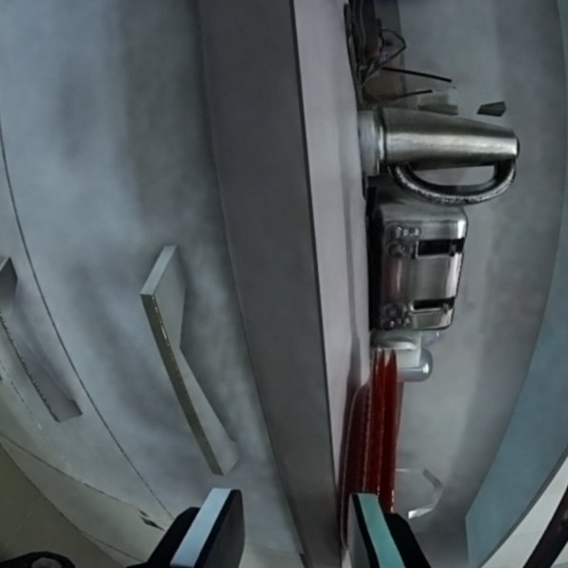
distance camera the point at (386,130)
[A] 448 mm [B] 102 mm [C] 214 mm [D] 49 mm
[A]
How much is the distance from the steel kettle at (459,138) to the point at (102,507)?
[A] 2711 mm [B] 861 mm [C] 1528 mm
[B]
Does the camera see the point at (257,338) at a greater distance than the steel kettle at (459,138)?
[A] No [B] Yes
[A]
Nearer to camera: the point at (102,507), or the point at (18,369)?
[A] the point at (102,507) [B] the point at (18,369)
[B]
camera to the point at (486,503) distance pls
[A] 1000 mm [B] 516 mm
[A]
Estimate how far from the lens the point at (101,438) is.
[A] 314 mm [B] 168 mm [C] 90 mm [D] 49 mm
[A]
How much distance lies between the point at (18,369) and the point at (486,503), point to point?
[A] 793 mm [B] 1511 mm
[B]
